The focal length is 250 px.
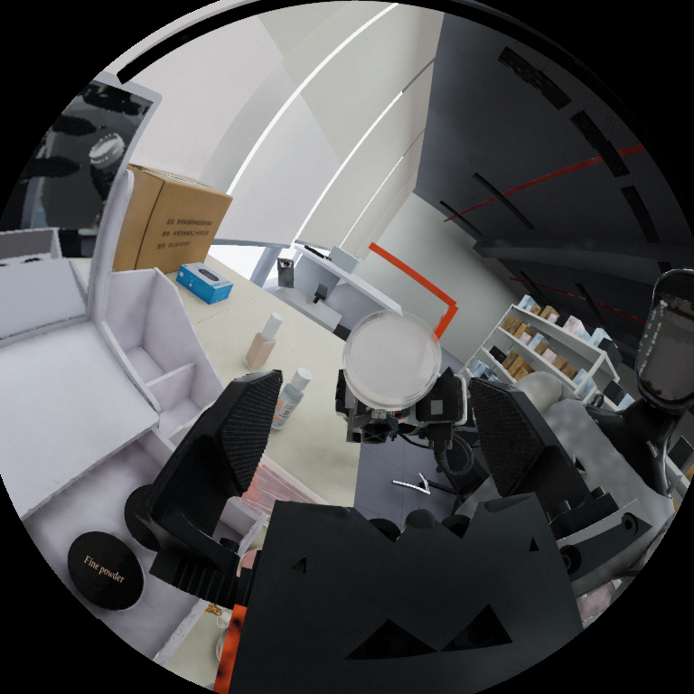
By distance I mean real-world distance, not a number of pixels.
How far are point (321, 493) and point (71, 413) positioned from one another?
0.299m

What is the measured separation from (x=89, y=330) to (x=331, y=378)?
0.481 m

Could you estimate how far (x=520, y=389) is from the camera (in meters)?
0.277

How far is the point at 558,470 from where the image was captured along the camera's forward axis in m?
0.045

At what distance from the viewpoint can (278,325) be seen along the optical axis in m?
0.408

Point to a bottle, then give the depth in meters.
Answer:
(262, 353), 0.419 meters

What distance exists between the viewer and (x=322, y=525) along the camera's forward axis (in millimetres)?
23

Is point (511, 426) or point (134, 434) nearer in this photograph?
point (511, 426)

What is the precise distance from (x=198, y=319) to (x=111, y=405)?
1.214 feet

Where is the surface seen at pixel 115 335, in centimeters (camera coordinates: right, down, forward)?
(-30.2, -1.5, 23.4)

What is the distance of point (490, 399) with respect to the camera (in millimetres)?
81

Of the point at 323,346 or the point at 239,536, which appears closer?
the point at 239,536

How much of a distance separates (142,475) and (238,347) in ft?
1.143

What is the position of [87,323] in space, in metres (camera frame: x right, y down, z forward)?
(-0.232, -0.021, 0.142)

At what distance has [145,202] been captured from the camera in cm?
32.1

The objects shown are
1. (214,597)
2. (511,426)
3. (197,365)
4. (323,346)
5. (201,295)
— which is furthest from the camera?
(323,346)

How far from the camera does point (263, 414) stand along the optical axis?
0.276 ft

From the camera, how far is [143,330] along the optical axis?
0.284 meters
